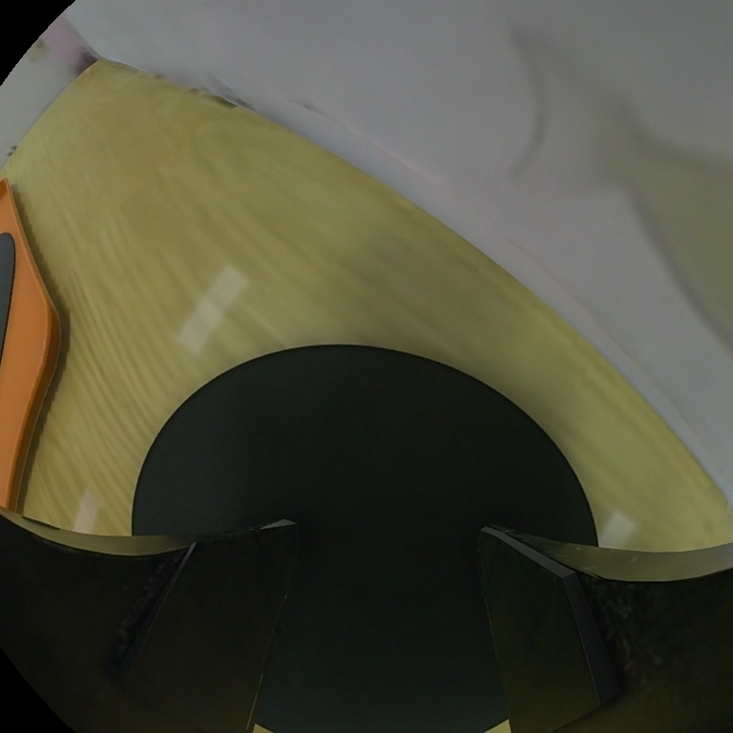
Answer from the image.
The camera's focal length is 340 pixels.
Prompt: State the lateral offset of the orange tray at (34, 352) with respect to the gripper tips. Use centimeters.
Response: 19.4 cm to the left.

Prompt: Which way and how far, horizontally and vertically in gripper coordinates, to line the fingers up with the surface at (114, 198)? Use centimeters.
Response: You'd move 15.2 cm to the left and 11.4 cm up.

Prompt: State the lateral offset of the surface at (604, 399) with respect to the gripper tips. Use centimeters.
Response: 7.5 cm to the right.

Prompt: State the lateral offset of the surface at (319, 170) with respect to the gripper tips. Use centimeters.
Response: 2.9 cm to the left.

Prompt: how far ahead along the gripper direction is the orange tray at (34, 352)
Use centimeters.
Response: 3.3 cm in the pointing direction.

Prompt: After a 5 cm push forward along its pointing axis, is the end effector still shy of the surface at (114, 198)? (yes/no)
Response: Yes.

